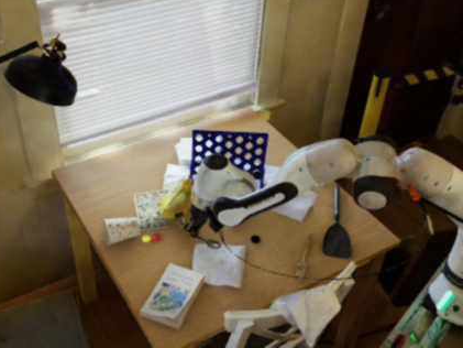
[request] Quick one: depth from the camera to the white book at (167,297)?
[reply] About 1.74 m from the camera.
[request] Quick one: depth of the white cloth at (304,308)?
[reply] About 1.54 m from the camera.
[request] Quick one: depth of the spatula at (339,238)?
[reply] About 1.93 m from the camera.
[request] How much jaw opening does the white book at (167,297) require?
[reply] Around 0.12 m, I'd say.
